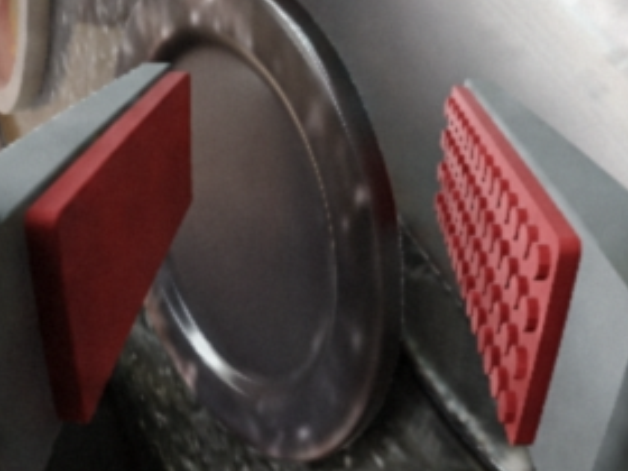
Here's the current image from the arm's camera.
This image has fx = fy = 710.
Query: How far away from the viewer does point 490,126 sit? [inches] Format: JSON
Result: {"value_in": 3}
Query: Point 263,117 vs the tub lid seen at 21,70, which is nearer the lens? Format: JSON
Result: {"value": "point 263,117"}
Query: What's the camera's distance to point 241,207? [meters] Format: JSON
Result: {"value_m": 0.15}
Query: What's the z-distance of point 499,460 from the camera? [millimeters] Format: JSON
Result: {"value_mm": 112}
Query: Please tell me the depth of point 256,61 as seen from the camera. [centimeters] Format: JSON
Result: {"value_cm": 13}
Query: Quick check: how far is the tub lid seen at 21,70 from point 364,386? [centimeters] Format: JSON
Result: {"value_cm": 19}
